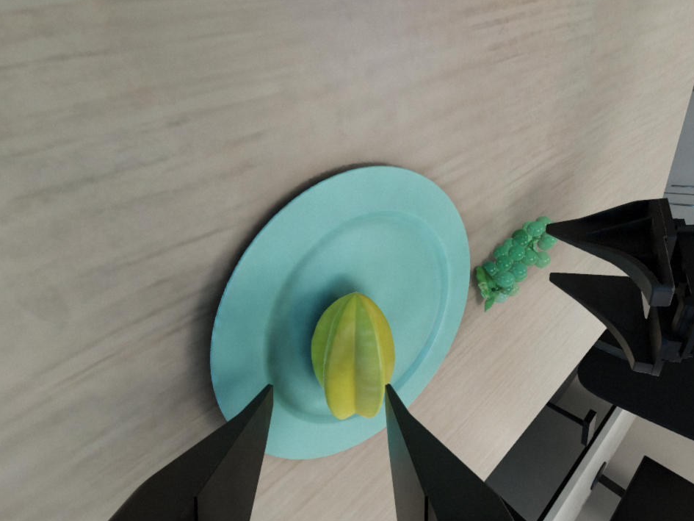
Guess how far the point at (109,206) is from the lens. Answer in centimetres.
13.7 centimetres
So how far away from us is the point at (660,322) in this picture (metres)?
0.233 metres
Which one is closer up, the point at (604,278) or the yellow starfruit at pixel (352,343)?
the yellow starfruit at pixel (352,343)
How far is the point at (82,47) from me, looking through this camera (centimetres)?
11.9 centimetres
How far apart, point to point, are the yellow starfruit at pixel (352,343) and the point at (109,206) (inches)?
5.7 inches
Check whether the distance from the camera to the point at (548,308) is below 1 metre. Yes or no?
yes
